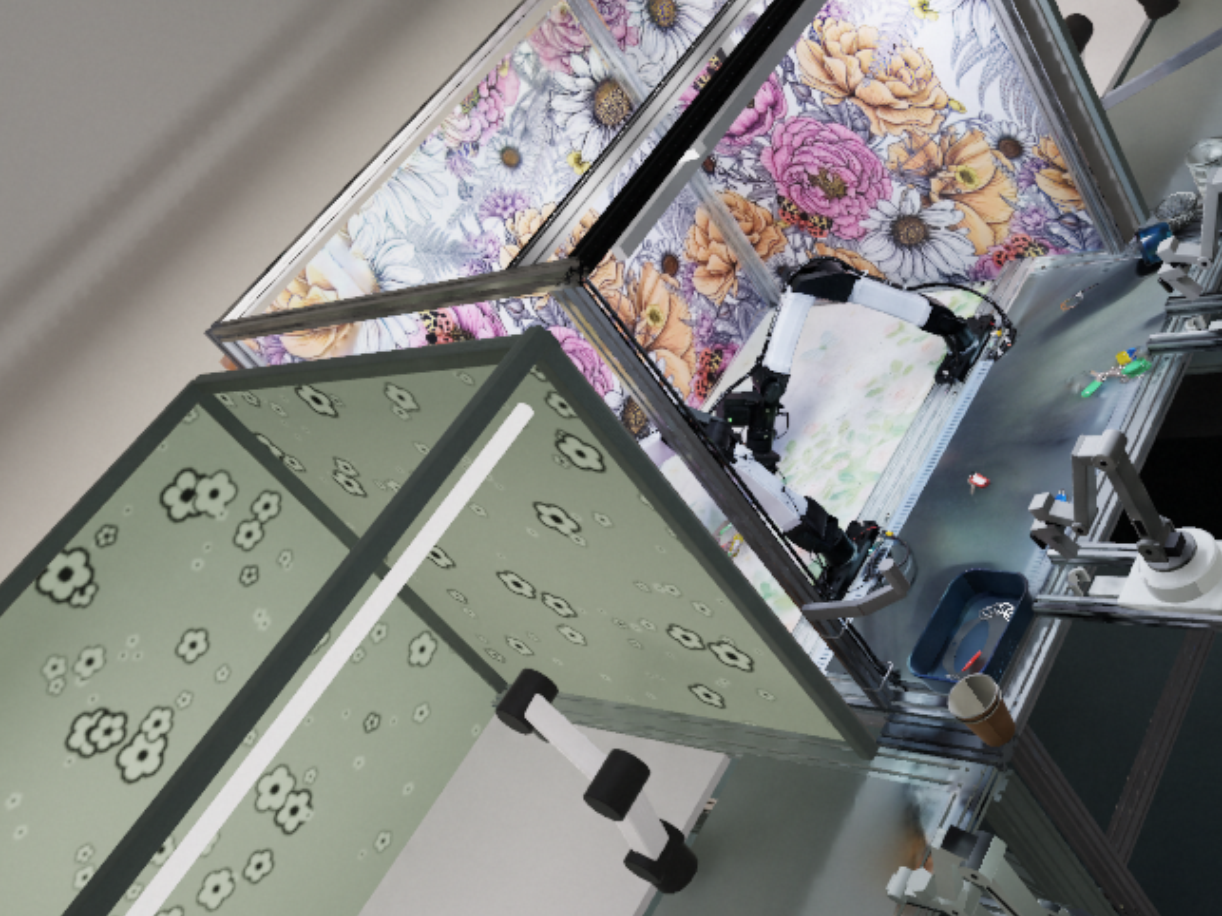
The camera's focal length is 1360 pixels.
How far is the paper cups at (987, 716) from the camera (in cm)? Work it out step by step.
Actual size ≈ 12.3 cm
Endpoints: (960, 680), (1007, 742)
Apparent size = √((1007 − 960)² + (742 − 680)²) = 78 px
Distance = focal length × actual size / apparent size = 1360 × 12.3 / 78 = 214.5 cm
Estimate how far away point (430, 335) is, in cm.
293.6
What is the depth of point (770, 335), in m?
2.824
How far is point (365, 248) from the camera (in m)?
2.832
